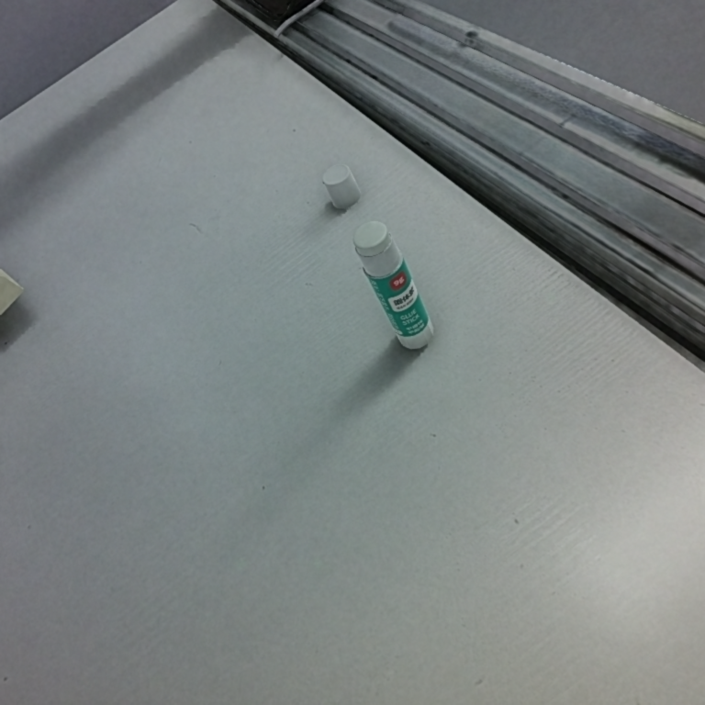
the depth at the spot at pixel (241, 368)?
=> 368 millimeters
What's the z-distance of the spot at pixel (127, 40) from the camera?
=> 693 millimeters
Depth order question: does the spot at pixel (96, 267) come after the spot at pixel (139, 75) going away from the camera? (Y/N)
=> N
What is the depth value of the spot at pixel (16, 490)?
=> 377 millimeters
